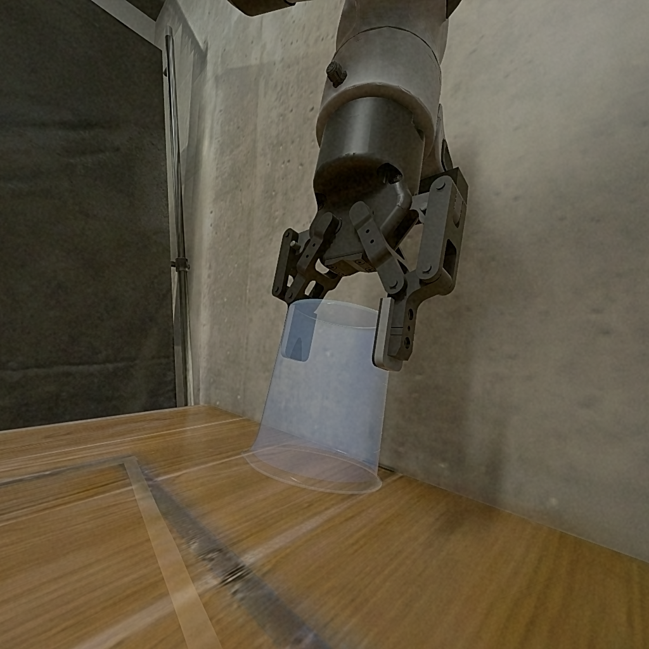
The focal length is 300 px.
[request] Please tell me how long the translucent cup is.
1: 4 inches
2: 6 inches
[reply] 1
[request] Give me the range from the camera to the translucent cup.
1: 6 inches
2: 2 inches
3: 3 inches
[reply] 1
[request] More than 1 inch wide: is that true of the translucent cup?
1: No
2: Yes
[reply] 2
